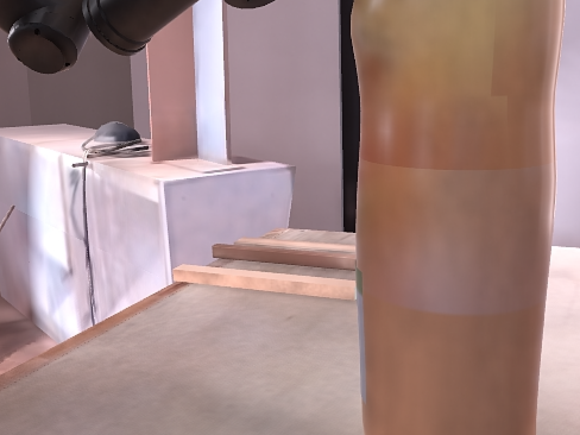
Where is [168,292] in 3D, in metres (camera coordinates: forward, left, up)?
(0.647, 0.115, -0.071)

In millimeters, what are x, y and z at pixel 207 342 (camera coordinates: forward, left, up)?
(526, 63, -96)

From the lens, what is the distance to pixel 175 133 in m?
2.055

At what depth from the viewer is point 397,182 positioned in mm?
285

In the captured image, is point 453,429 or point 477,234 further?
point 453,429

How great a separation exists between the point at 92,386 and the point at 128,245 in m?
1.541

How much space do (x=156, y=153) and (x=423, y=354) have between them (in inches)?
71.90

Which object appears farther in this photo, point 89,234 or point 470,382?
point 89,234

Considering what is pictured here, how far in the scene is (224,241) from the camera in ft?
6.085

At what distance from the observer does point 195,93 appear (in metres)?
2.055

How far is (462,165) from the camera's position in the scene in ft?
0.889

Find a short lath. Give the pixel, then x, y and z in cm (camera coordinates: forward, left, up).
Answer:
(294,285), at (63.4, -0.4, -6.2)

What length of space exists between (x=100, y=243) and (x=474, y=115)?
197.7 centimetres

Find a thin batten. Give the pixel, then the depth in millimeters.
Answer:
(225, 250), 757 millimeters

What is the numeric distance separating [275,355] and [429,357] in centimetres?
22.3

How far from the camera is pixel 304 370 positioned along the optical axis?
475mm

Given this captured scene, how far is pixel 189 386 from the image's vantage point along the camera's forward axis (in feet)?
1.487

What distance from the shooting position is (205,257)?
6.002 ft

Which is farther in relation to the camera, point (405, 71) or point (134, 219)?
point (134, 219)
